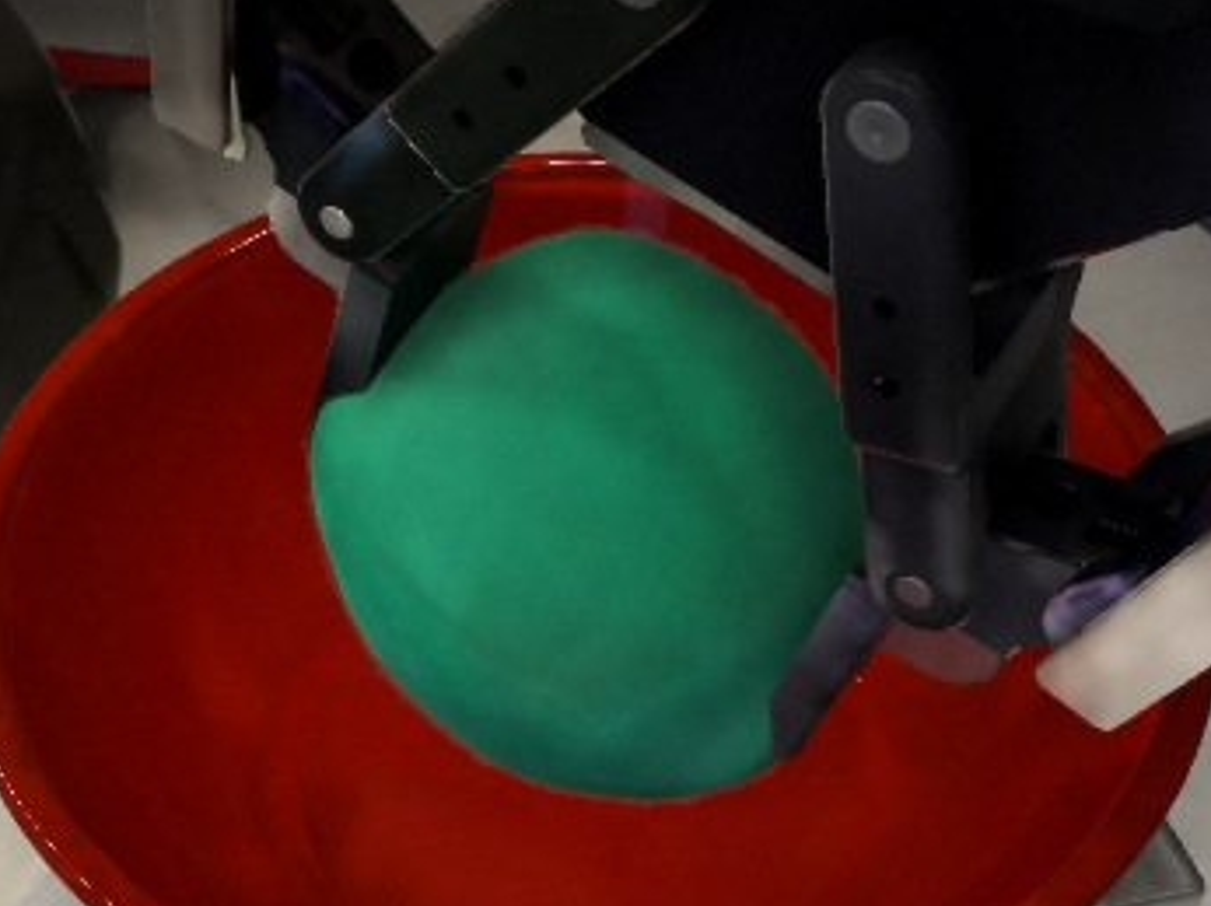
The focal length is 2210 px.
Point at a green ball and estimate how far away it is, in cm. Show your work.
Position in the image: (568, 428)
Endpoints: (484, 765), (675, 244)
Apparent span = sqrt((675 - 484)**2 + (765 - 244)**2) = 555 px
True span ~ 6.6 cm
Depth = focal length * true span / apparent span = 2210 * 6.6 / 555 = 26.3 cm
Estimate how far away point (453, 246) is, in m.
0.26
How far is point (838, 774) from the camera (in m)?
0.32
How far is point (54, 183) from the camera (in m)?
1.05
